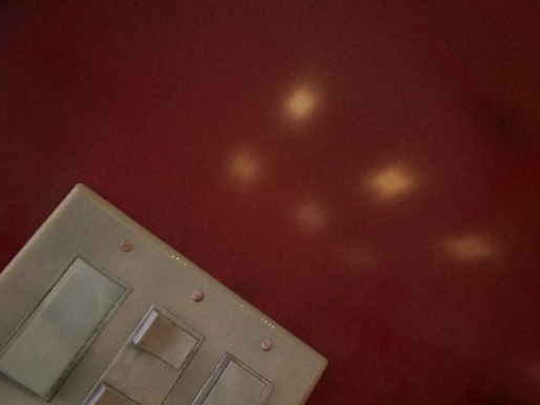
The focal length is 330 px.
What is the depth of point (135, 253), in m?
0.169
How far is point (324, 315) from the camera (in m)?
0.197
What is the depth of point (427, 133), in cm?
22.4
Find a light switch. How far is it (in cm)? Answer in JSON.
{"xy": [133, 378], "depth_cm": 16.3}
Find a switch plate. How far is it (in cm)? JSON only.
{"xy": [236, 329], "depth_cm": 17.7}
